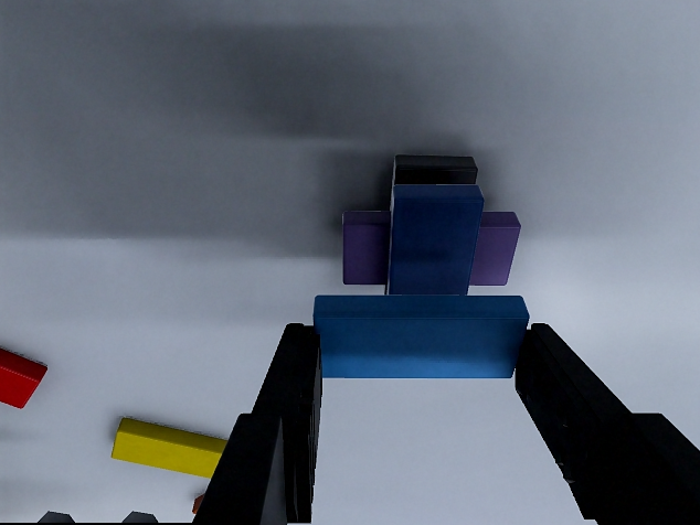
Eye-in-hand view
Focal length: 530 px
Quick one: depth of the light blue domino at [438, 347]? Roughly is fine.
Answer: 11 centimeters
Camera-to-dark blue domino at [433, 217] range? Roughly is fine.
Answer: 12 centimeters
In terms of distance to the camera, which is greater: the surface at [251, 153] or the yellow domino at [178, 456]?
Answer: the yellow domino at [178, 456]
